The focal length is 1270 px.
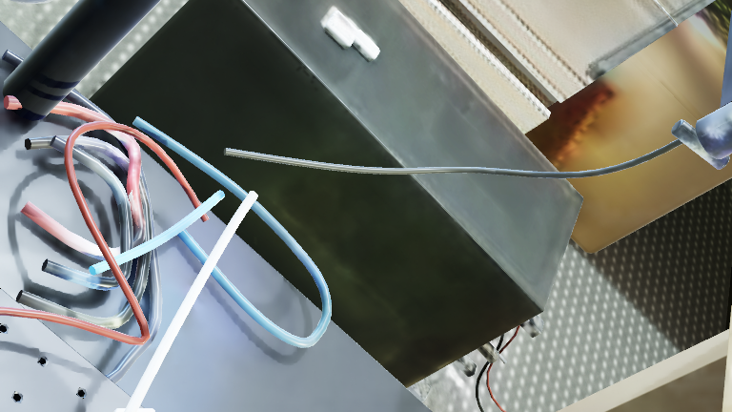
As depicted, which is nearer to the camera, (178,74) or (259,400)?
(259,400)

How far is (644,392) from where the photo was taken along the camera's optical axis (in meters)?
1.468

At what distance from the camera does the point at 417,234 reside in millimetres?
1477

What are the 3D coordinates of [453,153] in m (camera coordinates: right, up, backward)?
(0.104, 0.063, -1.509)

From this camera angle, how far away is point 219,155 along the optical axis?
1511 mm

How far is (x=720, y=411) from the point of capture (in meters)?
1.452

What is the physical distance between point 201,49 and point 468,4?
2.202 feet

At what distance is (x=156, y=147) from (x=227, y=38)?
0.703 metres

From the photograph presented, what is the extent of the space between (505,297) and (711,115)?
81.7 centimetres

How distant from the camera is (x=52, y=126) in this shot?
722mm

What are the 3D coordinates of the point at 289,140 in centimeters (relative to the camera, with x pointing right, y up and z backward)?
(-8.9, 7.5, -146.3)

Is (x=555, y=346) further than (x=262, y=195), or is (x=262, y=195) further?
(x=555, y=346)

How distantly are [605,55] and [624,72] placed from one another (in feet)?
0.717

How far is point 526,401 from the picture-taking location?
7.035ft

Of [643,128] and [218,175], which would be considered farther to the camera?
[643,128]

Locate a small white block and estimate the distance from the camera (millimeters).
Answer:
[366,47], 1472 millimeters

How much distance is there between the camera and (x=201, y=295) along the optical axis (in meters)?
0.738

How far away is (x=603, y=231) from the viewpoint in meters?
2.418
